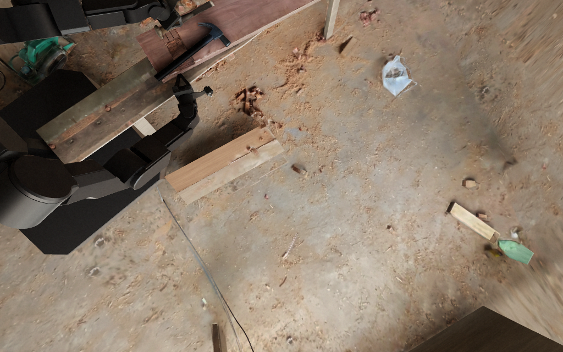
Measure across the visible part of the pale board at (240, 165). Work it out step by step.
Actual size: about 55.8 cm
Edge pixels: (182, 198), (280, 144)
Apparent size = sqrt((280 - 182)^2 + (198 - 144)^2) = 112 px
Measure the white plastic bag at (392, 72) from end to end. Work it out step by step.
Actual size: about 17.7 cm
Edge pixels: (385, 64), (406, 86)
Apparent size = sqrt((406 - 385)^2 + (86 - 64)^2) = 30 px
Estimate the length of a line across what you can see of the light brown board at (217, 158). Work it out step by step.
Actual size: about 55.8 cm
Edge pixels: (171, 184), (269, 130)
Apparent size = sqrt((269 - 171)^2 + (184 - 130)^2) = 112 px
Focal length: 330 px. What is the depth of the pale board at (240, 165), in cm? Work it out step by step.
Depth = focal length * actual size / apparent size = 330 * 55.8 / 112 = 164.4 cm
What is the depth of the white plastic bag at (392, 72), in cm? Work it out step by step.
Depth = focal length * actual size / apparent size = 330 * 17.7 / 30 = 194.7 cm
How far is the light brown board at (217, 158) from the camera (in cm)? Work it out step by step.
Depth = focal length * actual size / apparent size = 330 * 55.8 / 112 = 164.4 cm
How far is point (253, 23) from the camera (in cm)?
130.5
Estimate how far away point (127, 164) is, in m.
1.01
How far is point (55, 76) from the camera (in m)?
1.36
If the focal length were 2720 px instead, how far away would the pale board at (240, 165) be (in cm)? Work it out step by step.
Depth = focal length * actual size / apparent size = 2720 * 55.8 / 112 = 1355.1 cm
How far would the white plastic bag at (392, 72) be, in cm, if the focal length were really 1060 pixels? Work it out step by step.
Depth = focal length * actual size / apparent size = 1060 * 17.7 / 30 = 625.4 cm
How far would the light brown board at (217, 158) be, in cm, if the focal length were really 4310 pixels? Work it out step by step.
Depth = focal length * actual size / apparent size = 4310 * 55.8 / 112 = 2147.3 cm
